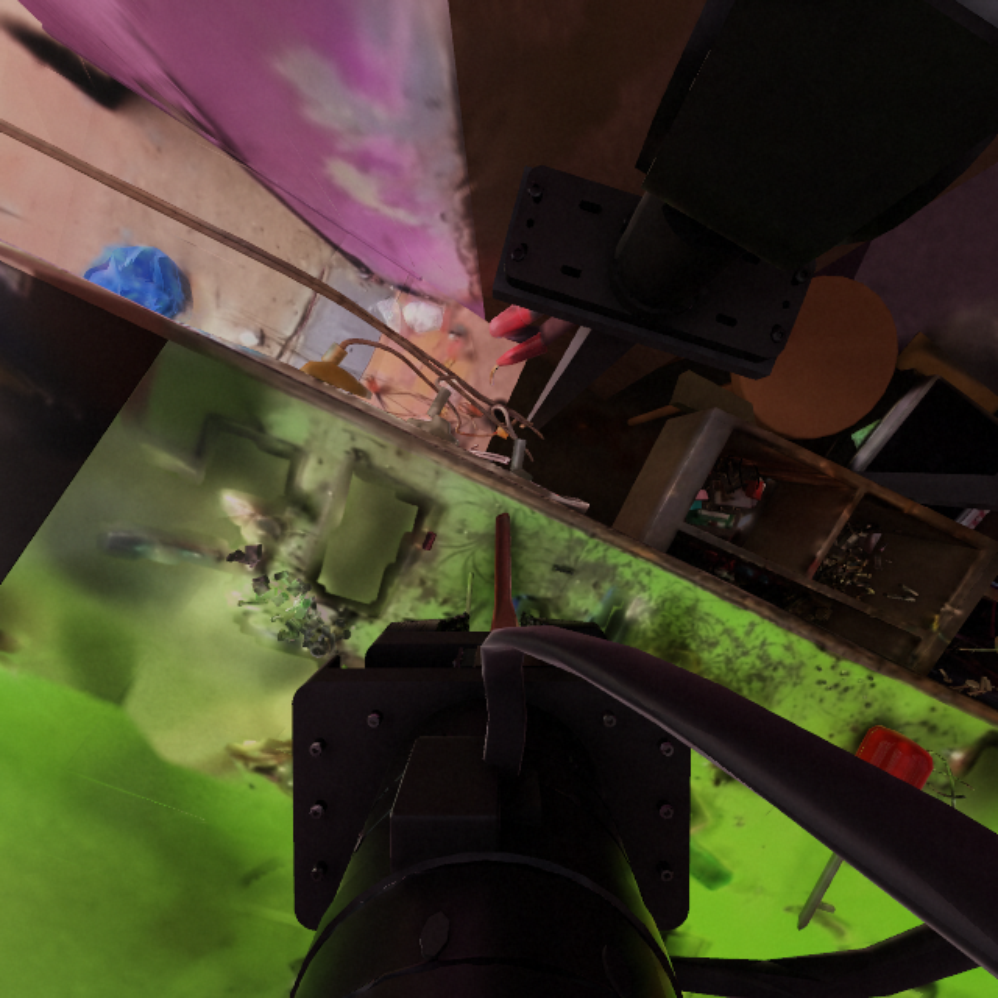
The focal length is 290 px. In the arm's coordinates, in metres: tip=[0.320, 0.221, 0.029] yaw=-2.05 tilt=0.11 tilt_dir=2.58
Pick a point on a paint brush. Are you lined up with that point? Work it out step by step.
Paint brush: pixel (501, 543)
Where the gripper would land: (496, 590)
Error right in the image ≈ 0.003 m
Error up in the image ≈ 0.037 m
Image right, in the arm's axes = (cos(yaw), sin(yaw)) = (cos(-2.05), sin(-2.05)) = (-0.461, -0.887)
Image up, in the arm's axes = (-sin(yaw), cos(yaw)) = (0.887, -0.461)
Move = error right × image right + error up × image up = 0.003 × (-0.461, -0.887) + 0.037 × (0.887, -0.461) = (0.031, -0.020) m
Target = tip + move = (0.320, 0.221) + (0.031, -0.020) = (0.351, 0.201) m
Length of the move = √(0.031² + (-0.020)²) = 0.037 m
Lined up (within 0.02 m)? 0.037 ≥ 0.02, so no
